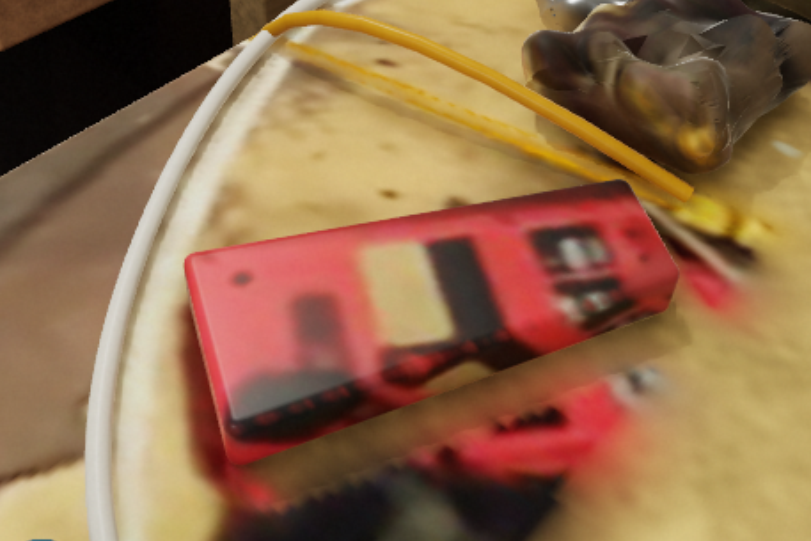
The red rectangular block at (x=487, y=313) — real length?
4.2 in
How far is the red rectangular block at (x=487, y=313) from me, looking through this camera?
8.3 in
